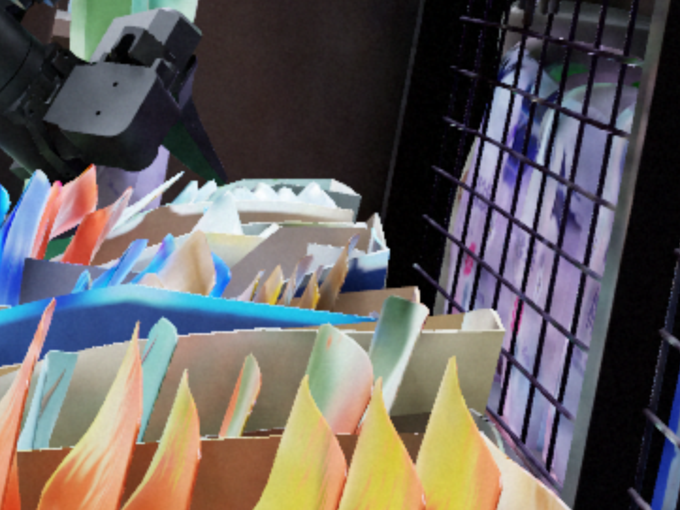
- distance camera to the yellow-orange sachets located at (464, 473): 80 cm
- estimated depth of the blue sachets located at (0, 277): 131 cm
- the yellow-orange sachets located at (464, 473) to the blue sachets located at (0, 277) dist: 53 cm
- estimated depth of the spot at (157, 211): 150 cm
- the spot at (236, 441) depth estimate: 89 cm
